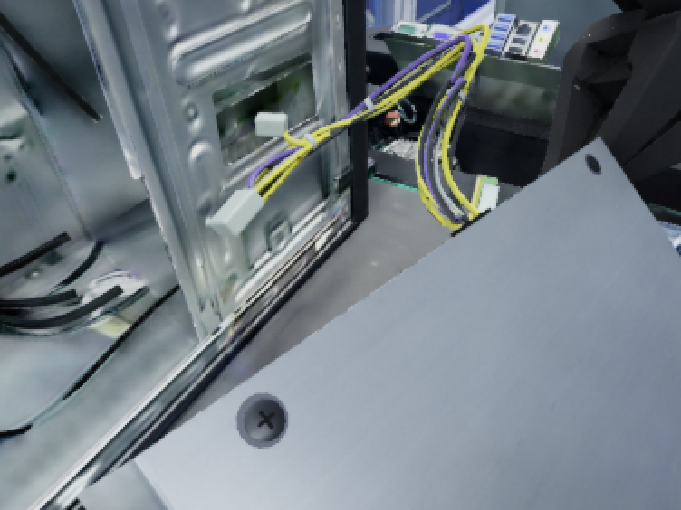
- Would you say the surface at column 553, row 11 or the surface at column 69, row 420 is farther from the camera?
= surface at column 553, row 11
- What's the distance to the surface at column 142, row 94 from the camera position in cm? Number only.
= 20.9
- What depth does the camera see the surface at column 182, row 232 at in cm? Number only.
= 24.8
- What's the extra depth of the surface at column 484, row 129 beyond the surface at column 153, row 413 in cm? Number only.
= 27.3
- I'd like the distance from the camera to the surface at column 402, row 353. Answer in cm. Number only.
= 8.3
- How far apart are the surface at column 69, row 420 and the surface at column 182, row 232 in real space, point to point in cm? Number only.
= 10.5
